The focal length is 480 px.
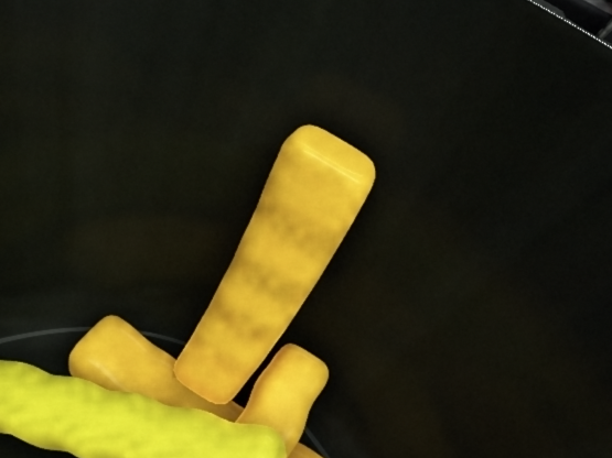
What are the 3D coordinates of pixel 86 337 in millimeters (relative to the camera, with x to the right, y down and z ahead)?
(-40, 20, 83)

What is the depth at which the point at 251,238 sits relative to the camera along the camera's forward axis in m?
0.06

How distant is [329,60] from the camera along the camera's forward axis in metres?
0.06

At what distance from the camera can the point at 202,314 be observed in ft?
0.32

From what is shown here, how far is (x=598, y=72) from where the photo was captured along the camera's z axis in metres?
0.05

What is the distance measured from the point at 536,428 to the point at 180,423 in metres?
0.05

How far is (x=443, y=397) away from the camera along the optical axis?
0.08 meters

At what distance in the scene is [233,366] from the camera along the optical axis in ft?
0.25

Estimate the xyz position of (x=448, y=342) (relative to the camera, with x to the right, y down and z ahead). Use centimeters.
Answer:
(2.1, 1.7, 7.3)

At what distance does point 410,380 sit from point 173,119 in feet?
0.18

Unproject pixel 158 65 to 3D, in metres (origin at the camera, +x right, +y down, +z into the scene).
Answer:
(-0.019, -0.021, 0.060)

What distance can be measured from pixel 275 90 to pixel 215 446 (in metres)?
0.05

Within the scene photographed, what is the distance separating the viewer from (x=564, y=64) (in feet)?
0.17

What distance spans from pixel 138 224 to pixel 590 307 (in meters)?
0.07

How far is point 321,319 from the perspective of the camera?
0.290 ft

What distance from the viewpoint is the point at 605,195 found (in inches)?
2.14
